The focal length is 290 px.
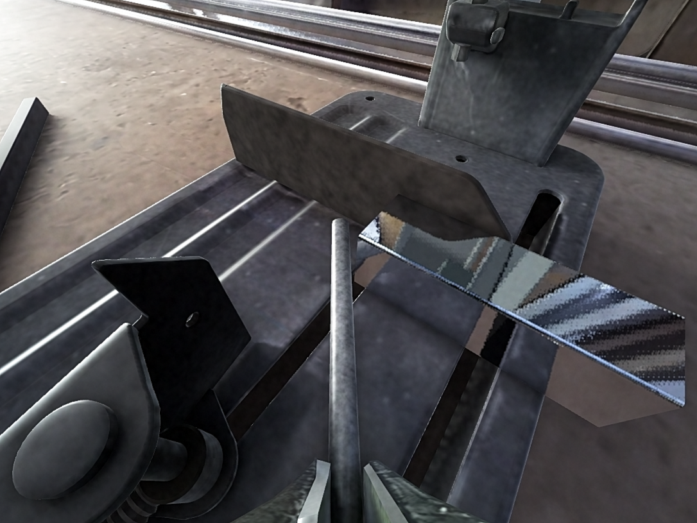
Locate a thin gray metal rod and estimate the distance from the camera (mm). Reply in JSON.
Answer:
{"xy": [344, 455], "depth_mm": 87}

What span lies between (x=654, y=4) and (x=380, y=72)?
0.468 metres

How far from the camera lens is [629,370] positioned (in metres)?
0.099

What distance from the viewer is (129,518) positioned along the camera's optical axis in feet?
0.269

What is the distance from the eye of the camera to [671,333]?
109 millimetres

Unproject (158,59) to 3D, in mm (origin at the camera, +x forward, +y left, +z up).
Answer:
(572, 387, 410)

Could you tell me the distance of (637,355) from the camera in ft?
0.337

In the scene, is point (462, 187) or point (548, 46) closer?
point (462, 187)

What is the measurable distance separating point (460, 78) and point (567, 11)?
6.8 centimetres

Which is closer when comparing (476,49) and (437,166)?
(437,166)

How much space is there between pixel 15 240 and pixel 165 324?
32.5 centimetres

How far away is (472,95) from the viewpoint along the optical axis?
237 mm

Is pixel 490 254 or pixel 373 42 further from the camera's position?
pixel 373 42

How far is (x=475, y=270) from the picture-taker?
0.404 feet

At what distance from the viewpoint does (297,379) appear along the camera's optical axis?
0.421 ft

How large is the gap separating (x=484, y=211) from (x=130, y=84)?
643 millimetres

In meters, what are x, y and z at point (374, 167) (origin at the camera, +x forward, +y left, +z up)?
(0.154, -0.013, 0.050)

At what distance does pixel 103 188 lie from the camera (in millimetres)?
316
